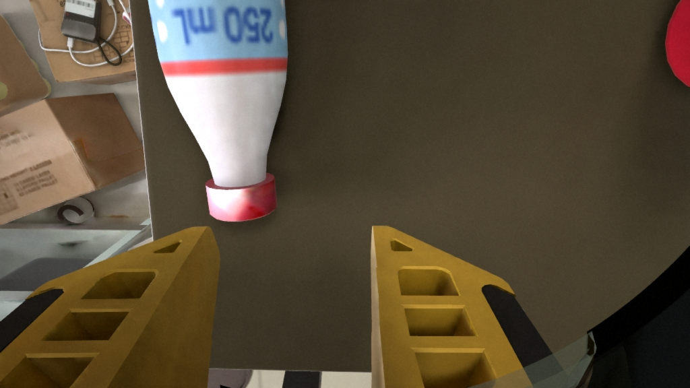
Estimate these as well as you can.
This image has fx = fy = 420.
How far must the fingertips go to be at the spot at <358, 318>? 0.111 m
How far are the gripper fingertips from the bleach bottle at <216, 102>? 0.058 m
What is the depth gap between the gripper fingertips and the spot at <341, 337>, along the approach direction only? 0.028 m
